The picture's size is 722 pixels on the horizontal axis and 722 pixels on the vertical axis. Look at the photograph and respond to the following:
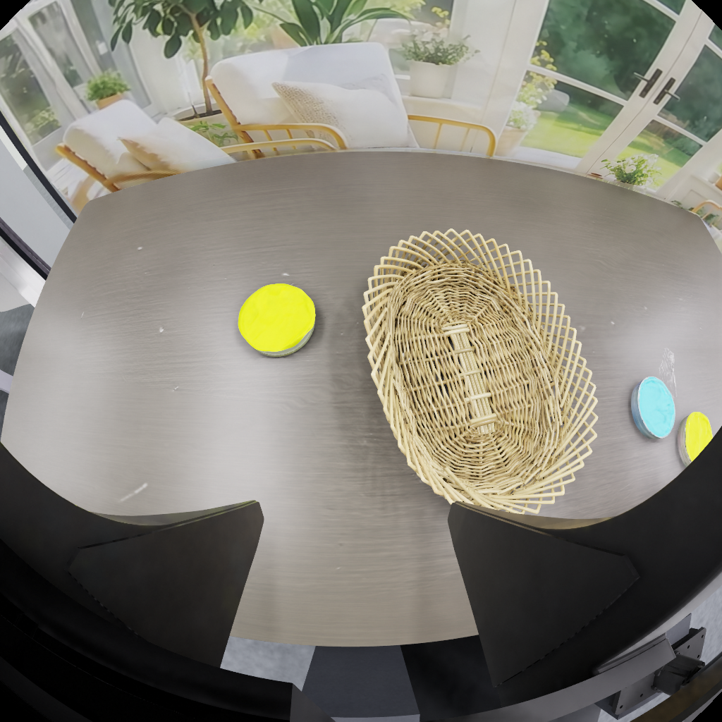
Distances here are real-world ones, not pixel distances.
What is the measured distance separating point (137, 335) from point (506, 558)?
48.0 cm

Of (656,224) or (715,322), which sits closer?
(715,322)

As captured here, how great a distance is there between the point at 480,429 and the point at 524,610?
0.968 feet

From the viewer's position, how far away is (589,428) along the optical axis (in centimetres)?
27.6

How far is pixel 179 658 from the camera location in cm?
1.0

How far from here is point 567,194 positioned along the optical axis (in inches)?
20.15

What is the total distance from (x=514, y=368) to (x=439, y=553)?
228 millimetres

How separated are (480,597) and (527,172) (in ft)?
2.263

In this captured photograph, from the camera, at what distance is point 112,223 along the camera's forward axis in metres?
0.485

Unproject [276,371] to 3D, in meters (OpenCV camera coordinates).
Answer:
(-0.096, 0.012, 0.375)

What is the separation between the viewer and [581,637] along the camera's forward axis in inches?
1.41

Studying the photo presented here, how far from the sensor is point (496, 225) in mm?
466

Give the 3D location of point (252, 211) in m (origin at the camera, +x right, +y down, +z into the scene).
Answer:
(-0.169, -0.233, 0.474)

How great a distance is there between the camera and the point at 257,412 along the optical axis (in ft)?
1.168

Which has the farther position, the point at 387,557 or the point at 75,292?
the point at 75,292

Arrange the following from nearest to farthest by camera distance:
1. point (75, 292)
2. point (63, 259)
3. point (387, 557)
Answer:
1. point (387, 557)
2. point (75, 292)
3. point (63, 259)

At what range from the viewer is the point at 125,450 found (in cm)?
33.4
